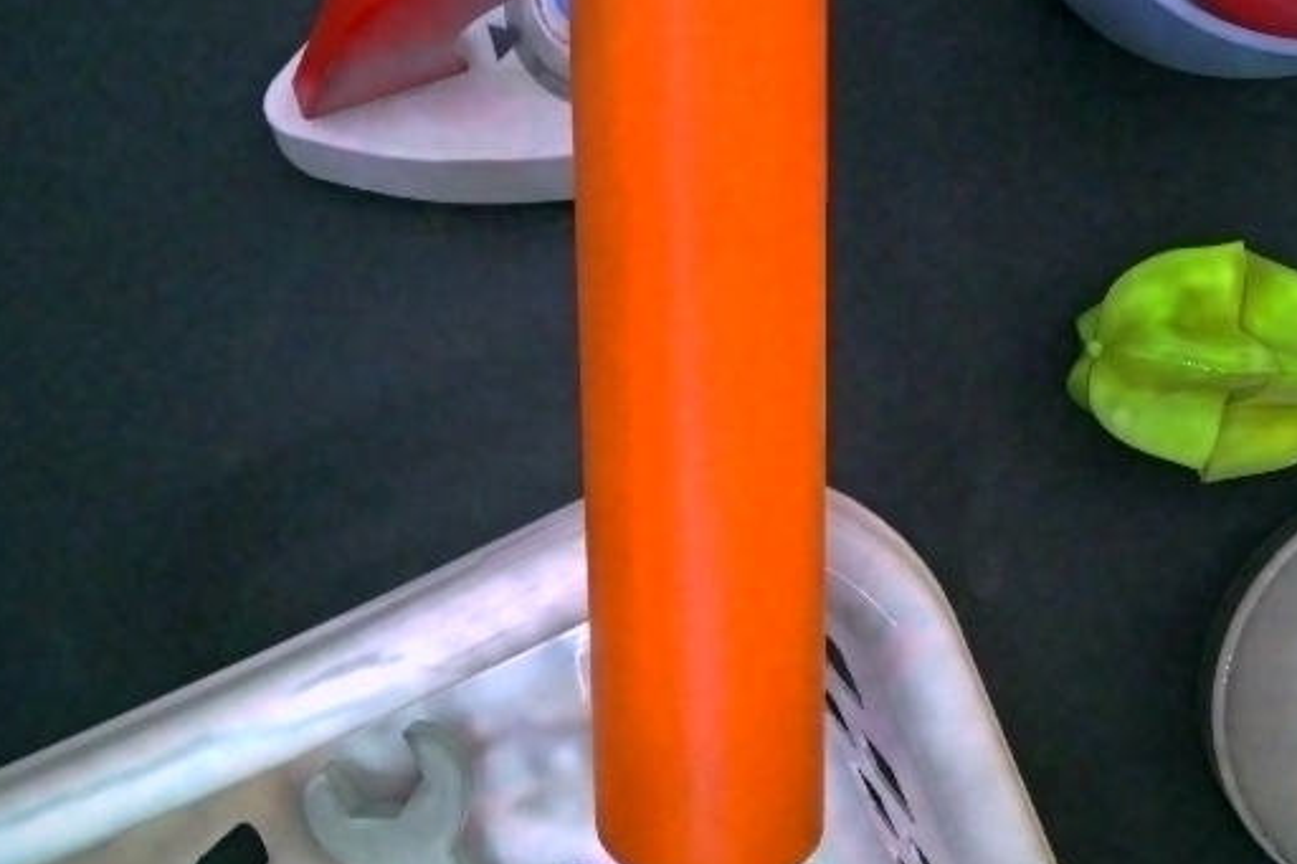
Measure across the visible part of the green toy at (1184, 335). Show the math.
Physical span ≈ 4.9 cm
Edge pixels: (1109, 432), (1245, 259)
Span in the image = √((1245 − 1109)² + (432 − 259)²) = 220 px
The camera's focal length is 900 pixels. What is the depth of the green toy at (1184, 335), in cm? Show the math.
Depth = focal length × physical span ÷ span in the image = 900 × 4.9 ÷ 220 = 20.0 cm
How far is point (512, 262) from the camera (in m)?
0.24
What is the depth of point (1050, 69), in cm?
23.6
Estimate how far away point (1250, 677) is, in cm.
23.0
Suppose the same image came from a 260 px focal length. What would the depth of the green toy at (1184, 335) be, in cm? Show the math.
Depth = focal length × physical span ÷ span in the image = 260 × 4.9 ÷ 220 = 5.8 cm
